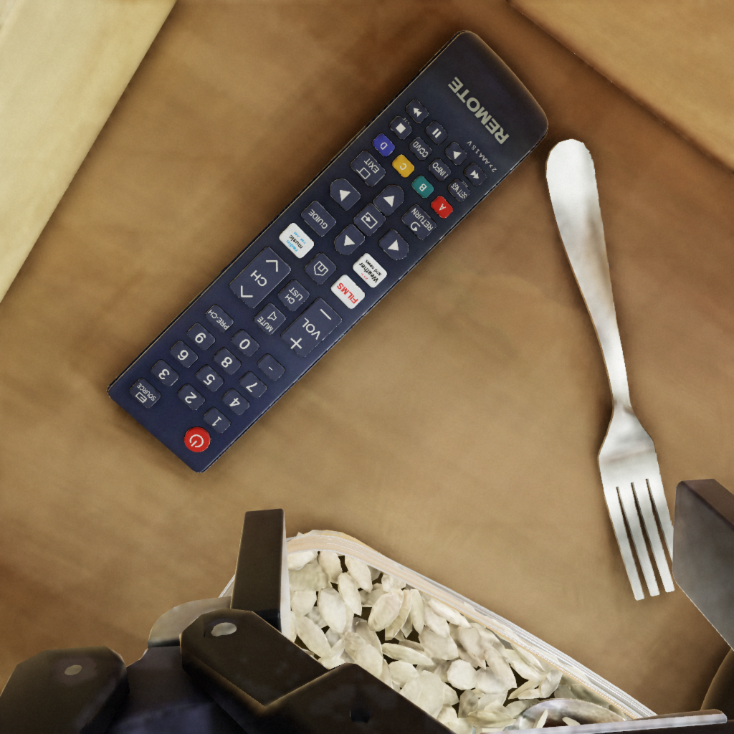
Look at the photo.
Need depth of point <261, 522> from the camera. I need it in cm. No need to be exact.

~15 centimetres

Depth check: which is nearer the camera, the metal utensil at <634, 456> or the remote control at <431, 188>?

the remote control

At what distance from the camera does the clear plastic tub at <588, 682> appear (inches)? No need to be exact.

~11 inches

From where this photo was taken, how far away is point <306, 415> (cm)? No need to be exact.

~32 centimetres

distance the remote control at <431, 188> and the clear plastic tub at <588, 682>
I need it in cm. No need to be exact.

~16 centimetres

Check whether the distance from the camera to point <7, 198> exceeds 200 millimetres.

yep

